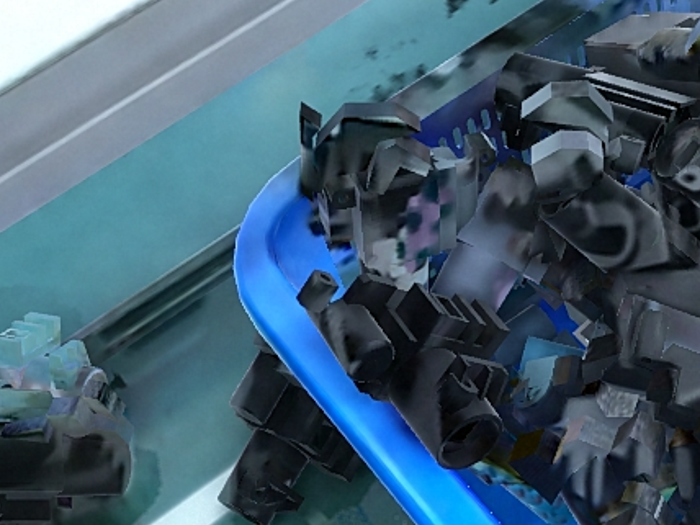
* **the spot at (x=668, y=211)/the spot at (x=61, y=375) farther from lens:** spot at (x=61, y=375)
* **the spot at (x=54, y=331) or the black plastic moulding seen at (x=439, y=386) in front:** black plastic moulding seen at (x=439, y=386)
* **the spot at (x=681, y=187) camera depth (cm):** 40.4
